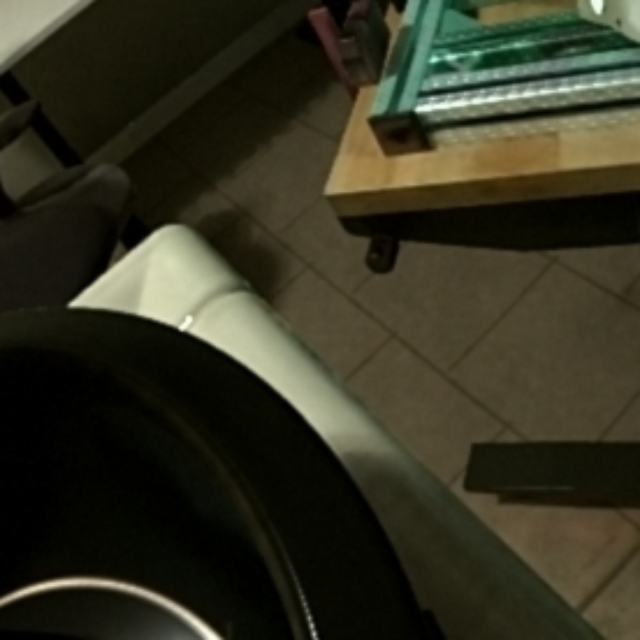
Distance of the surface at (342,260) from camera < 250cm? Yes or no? Yes
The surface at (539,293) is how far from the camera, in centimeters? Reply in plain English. The distance between the lens and the surface at (539,293) is 126.3cm.
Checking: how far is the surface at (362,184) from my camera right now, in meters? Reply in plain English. The surface at (362,184) has a depth from the camera of 0.522m.
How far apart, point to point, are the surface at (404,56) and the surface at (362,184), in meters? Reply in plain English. Measured in 3D, the distance from the surface at (404,56) to the surface at (362,184) is 0.114m.
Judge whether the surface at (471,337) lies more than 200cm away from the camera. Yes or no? No
